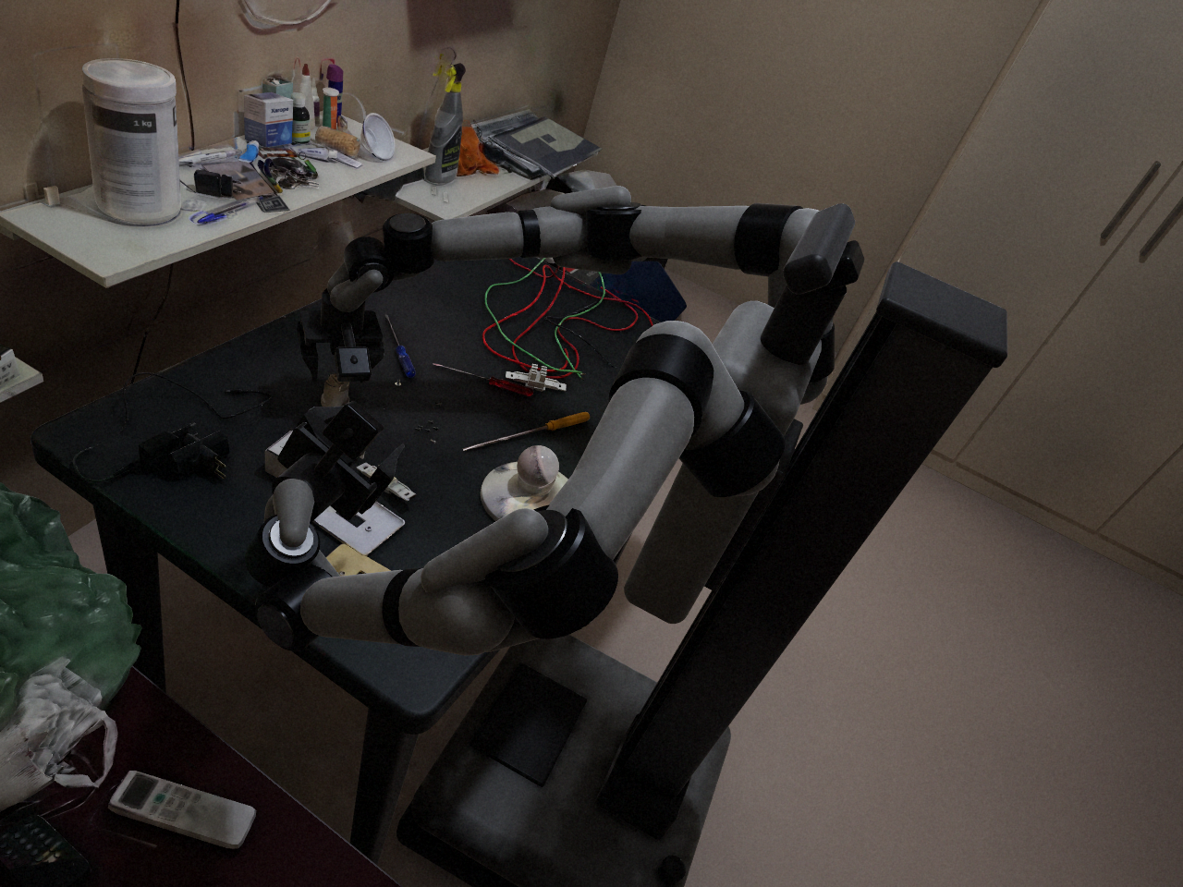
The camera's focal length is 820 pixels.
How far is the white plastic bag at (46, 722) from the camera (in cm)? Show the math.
True size ≈ 11.7 cm
Edge pixels: (35, 676), (62, 785)
Size in pixels = sqrt((62 - 35)^2 + (785 - 676)^2) = 112 px
Distance = focal length * true size / size in pixels = 820 * 11.7 / 112 = 85.7 cm
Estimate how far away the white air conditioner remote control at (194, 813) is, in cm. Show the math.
True size ≈ 14.7 cm
Edge pixels: (116, 789), (249, 830)
Size in pixels = sqrt((249 - 116)^2 + (830 - 789)^2) = 139 px
Distance = focal length * true size / size in pixels = 820 * 14.7 / 139 = 86.7 cm
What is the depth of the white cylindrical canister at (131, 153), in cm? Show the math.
True size ≈ 18.8 cm
Edge pixels: (129, 103), (135, 223)
Size in pixels = sqrt((135 - 129)^2 + (223 - 103)^2) = 120 px
Distance = focal length * true size / size in pixels = 820 * 18.8 / 120 = 128.5 cm
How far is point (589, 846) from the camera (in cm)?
135.9
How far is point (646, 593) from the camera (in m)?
1.081
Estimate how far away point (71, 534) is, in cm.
175.3
